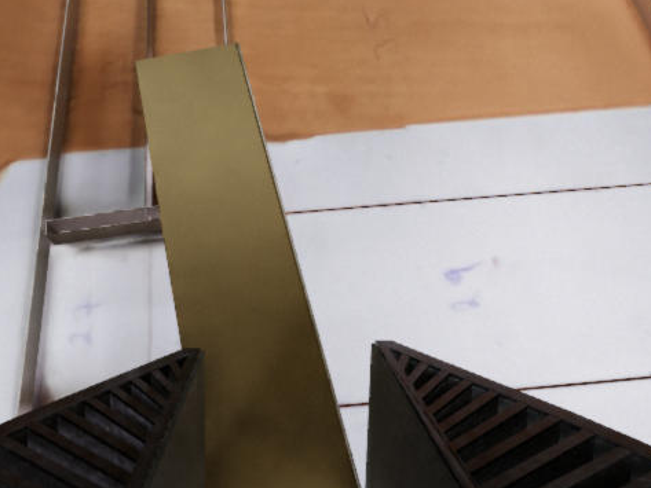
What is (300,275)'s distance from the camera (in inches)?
3.73

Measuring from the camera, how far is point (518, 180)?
0.199m

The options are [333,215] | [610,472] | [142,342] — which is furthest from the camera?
[333,215]

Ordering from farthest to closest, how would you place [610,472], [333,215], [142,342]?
[333,215]
[142,342]
[610,472]

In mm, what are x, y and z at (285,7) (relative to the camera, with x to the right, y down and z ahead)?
(-19, -105, 221)

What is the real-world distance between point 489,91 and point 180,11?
13.5 centimetres

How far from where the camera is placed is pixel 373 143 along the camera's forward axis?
0.651 feet

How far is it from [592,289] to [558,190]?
38mm

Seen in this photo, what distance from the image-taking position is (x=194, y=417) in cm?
6.8

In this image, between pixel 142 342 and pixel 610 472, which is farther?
pixel 142 342

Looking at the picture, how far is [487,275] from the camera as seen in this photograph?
0.183 meters

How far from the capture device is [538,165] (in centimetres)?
20.2

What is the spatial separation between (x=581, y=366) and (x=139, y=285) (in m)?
0.145

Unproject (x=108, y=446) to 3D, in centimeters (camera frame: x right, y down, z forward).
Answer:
(-2.2, 2.0, 5.0)

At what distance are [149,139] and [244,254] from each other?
3.2cm

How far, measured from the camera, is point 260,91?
20.3 centimetres

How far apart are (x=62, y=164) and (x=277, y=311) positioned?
0.440ft

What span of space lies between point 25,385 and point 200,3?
0.553 feet

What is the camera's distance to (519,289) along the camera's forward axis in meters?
0.182

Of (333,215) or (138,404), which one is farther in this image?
(333,215)

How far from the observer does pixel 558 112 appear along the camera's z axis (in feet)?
0.697

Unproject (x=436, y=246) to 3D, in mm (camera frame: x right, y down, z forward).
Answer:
(38, 0, 185)
